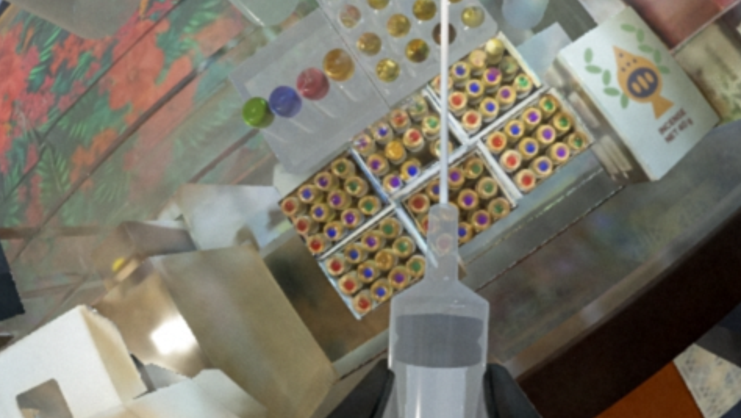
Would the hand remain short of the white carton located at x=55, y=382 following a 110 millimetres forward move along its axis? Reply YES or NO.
NO.
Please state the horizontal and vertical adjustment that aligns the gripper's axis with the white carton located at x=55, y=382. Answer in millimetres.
Left by 182 millimetres and down by 70 millimetres.
